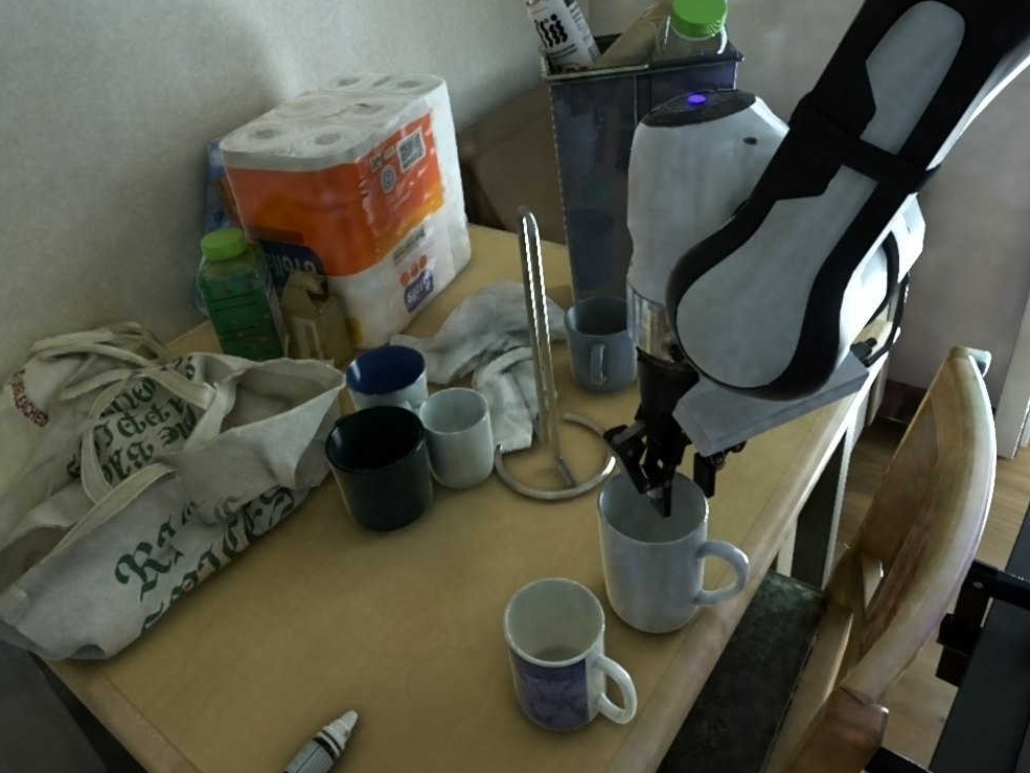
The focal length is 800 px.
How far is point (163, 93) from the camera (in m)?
1.144
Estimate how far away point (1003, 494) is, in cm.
171.6
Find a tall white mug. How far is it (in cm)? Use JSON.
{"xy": [671, 549], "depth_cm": 63.1}
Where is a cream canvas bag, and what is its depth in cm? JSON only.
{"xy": [201, 421], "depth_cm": 83.0}
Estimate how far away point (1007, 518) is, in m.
1.663
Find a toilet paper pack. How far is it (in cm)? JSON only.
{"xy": [337, 189], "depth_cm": 100.9}
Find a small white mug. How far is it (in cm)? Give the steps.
Location: (458, 447)
Opposite edges: (444, 389), (474, 485)
Size in pixels = sqrt((474 - 444)^2 + (485 - 389)^2) = 101 px
Physical size: about 10.9 cm
Distance = focal length * physical size / size in pixels = 800 * 10.9 / 101 = 86.3 cm
